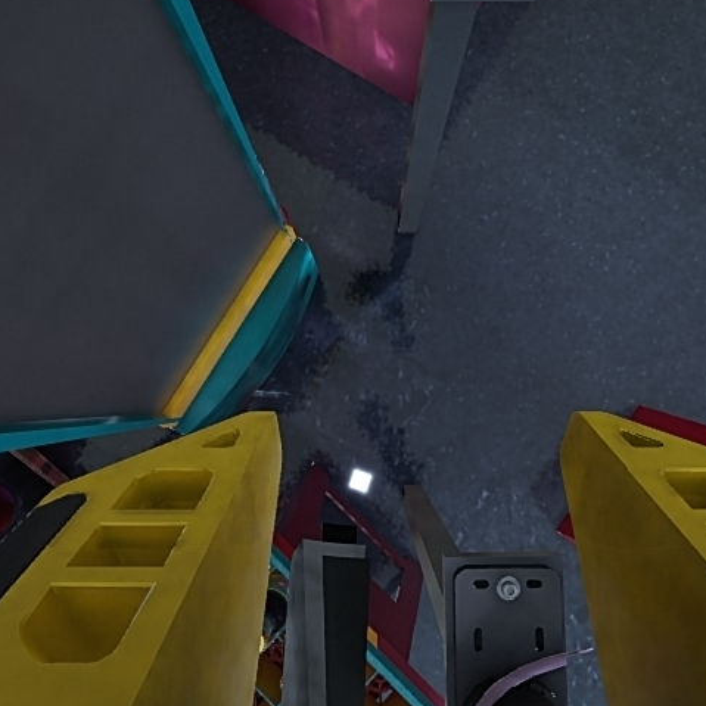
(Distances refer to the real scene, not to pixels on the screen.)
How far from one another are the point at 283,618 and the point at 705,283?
1203 mm

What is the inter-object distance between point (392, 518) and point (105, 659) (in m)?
1.31

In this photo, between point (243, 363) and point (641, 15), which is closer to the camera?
point (243, 363)

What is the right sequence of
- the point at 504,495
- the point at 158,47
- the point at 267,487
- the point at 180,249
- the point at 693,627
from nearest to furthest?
the point at 693,627 < the point at 267,487 < the point at 158,47 < the point at 180,249 < the point at 504,495

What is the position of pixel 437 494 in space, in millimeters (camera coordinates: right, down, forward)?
(191, 318, 1311)

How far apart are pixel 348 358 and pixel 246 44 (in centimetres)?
80.4

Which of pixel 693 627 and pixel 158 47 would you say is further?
pixel 158 47

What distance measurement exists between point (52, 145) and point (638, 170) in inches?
52.00

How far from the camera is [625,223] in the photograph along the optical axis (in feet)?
4.42

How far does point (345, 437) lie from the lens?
1.33 metres

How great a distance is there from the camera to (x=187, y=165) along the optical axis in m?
0.63

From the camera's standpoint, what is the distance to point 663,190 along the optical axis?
1.35 metres

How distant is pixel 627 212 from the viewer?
4.426 feet

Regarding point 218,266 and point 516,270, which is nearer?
point 218,266

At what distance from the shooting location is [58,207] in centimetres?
48.3

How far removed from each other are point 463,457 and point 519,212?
588 millimetres

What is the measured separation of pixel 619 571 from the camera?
0.09 m

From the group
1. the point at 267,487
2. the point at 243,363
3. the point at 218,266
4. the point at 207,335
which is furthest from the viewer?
the point at 243,363

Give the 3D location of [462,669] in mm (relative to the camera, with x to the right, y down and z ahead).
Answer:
(71, 205, 378)

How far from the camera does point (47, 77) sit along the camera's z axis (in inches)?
15.69

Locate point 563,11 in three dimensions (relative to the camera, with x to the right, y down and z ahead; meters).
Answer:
(0.518, -0.839, 1.394)

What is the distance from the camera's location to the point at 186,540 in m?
0.07

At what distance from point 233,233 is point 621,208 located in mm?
962
